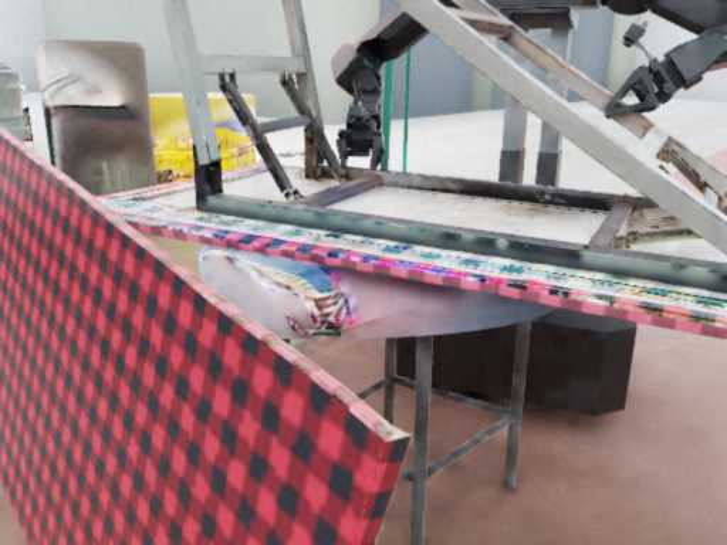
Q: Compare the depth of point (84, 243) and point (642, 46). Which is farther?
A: point (642, 46)
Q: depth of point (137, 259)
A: 745 millimetres
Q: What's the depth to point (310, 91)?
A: 1322 millimetres
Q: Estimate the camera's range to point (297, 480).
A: 524 millimetres
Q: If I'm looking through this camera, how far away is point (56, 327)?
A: 937 millimetres
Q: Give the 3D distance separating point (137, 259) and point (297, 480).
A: 359 millimetres
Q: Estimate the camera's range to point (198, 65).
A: 1032 millimetres
